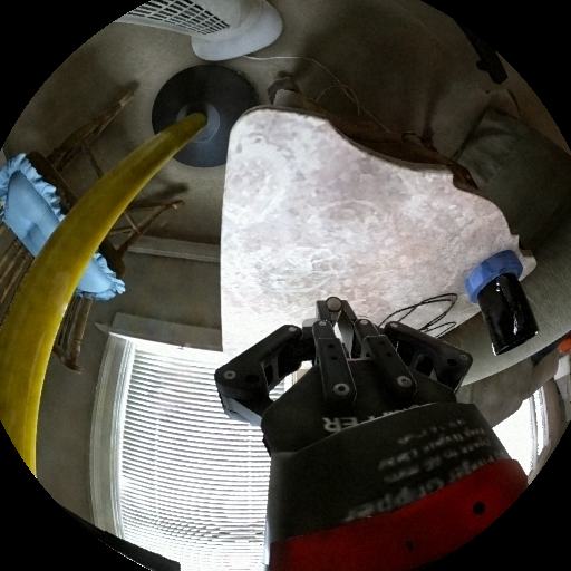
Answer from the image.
Query: The gripper must shift which way to line up with the blue tape roll seen at (x=473, y=283), left or right? Return JSON.
Result: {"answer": "right"}
Query: Robot, how far forward along the gripper's axis is the blue tape roll seen at (x=473, y=283) from your fingertips? [centimetres] Return JSON.
Result: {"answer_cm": 7.0}
